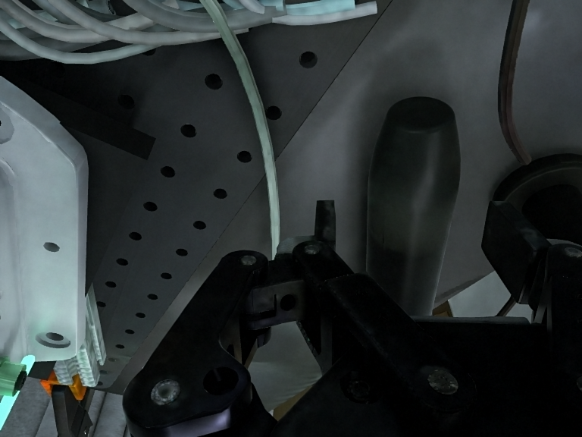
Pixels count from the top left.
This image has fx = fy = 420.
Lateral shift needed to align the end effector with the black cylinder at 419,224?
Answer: Right: 0.008 m
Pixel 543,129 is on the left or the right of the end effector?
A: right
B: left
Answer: A
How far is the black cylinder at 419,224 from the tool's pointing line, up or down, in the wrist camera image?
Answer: Down: 0.005 m
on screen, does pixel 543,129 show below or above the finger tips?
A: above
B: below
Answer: A
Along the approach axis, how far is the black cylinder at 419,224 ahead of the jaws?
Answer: 0.006 m
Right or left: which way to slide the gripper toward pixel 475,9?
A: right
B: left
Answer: A
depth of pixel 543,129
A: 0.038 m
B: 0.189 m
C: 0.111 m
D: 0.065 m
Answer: B
